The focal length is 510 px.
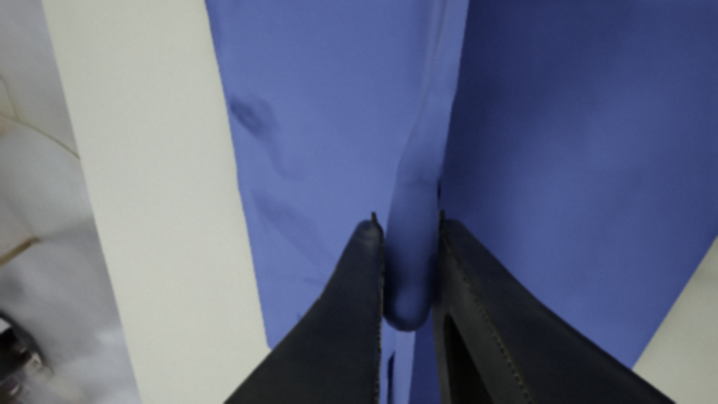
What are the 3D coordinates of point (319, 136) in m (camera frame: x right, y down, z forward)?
(-0.020, -0.032, 0.249)

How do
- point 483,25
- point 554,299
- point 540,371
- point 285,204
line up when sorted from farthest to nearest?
point 285,204
point 554,299
point 483,25
point 540,371

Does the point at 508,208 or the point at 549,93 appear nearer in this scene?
the point at 549,93

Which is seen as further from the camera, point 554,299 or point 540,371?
point 554,299

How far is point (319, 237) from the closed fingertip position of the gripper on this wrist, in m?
0.192

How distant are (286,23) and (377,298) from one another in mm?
178

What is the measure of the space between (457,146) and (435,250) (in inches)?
4.86

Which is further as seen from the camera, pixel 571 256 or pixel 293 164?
pixel 293 164

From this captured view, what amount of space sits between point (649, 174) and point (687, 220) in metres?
0.022

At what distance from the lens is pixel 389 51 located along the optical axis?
0.665ft

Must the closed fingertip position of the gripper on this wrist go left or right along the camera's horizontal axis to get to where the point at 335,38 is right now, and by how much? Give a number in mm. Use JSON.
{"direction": "left", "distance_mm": 19}

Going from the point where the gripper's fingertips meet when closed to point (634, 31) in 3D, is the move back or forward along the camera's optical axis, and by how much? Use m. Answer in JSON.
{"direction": "forward", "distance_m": 0.051}

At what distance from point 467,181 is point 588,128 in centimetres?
5.4

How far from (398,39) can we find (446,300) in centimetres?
13.7

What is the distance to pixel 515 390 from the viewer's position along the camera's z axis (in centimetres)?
5.3

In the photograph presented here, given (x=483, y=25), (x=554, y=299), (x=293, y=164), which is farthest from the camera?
(x=293, y=164)

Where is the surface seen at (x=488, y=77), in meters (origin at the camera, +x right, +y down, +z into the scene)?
(0.047, -0.045, 0.185)

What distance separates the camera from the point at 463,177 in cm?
21.7

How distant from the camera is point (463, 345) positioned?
0.091 meters

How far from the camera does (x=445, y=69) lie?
0.295ft

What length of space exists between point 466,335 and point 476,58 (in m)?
0.133

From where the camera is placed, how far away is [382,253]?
8.6 cm

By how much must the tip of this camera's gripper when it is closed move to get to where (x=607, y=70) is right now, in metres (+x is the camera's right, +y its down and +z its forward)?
(0.072, -0.051, 0.061)

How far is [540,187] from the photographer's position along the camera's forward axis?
20.3cm

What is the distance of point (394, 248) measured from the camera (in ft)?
0.293

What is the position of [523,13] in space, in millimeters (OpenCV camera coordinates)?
(54, -62, 167)

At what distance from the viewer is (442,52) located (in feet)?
0.302
